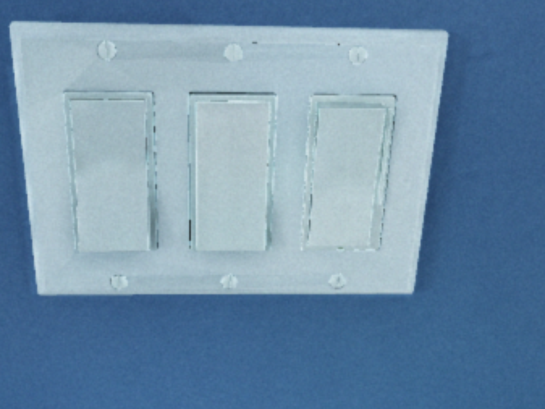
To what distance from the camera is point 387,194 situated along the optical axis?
0.898ft

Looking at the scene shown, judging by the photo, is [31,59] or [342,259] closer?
[31,59]

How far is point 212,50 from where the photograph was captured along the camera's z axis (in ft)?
0.801

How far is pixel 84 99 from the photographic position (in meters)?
0.246

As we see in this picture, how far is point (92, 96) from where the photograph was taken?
246 millimetres

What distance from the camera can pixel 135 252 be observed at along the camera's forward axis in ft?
0.904

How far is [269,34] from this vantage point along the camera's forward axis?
24.5 cm

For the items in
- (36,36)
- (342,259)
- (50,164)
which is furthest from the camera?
(342,259)

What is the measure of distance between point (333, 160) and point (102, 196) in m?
0.091

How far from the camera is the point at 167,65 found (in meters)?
0.245

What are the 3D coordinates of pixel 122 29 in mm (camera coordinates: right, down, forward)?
(-54, -63, 240)

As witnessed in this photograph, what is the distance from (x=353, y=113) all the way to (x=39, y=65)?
0.117 m

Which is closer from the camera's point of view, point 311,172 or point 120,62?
point 120,62

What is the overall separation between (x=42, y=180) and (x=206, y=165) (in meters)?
0.064

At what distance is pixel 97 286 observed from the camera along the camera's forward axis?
0.281m

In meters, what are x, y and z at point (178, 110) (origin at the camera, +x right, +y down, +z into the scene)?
(-0.035, -0.035, 0.252)

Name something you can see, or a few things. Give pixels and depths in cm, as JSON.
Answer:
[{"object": "wall light switch", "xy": [374, 59], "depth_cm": 25.0}, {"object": "switch paddle", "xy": [123, 188], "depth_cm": 26.0}]
